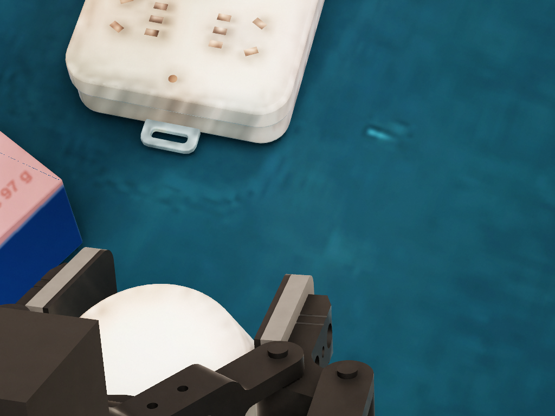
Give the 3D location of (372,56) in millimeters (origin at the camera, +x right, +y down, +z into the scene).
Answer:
(39, -63, 631)

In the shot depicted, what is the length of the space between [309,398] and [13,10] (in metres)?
0.346

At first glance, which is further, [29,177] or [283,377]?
[29,177]

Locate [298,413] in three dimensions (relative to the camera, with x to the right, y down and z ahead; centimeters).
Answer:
(0.5, 4.8, 35.5)

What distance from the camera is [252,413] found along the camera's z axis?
374 millimetres

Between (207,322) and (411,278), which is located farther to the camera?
(411,278)

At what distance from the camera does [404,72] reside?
0.627 metres

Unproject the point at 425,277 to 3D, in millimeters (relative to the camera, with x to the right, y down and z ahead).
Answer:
(57, 26, 583)

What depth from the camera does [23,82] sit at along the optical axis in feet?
2.072

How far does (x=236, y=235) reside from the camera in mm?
594

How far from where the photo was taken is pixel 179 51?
1.971 ft

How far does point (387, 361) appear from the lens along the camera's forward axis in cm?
56.7

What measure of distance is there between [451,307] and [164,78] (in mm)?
142

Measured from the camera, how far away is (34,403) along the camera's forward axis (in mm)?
225

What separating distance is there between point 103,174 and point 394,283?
0.125m

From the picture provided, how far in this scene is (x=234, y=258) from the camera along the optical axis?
0.590 metres

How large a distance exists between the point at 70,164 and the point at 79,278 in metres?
0.216

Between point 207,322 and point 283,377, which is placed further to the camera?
point 207,322

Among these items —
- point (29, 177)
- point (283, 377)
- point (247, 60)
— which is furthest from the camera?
point (247, 60)

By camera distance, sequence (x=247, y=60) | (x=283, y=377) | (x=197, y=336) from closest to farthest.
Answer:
(x=283, y=377)
(x=197, y=336)
(x=247, y=60)

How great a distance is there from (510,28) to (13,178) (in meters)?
0.219

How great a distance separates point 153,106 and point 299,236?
3.05 inches

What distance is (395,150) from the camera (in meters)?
0.609
